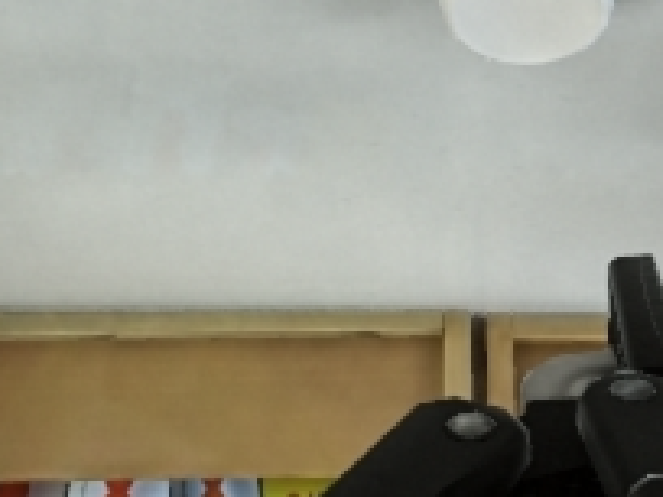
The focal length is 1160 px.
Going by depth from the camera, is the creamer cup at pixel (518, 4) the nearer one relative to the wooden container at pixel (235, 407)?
yes
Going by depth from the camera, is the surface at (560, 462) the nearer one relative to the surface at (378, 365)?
yes
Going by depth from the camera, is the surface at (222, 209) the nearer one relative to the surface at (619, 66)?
no
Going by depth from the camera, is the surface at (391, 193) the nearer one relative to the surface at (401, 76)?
no
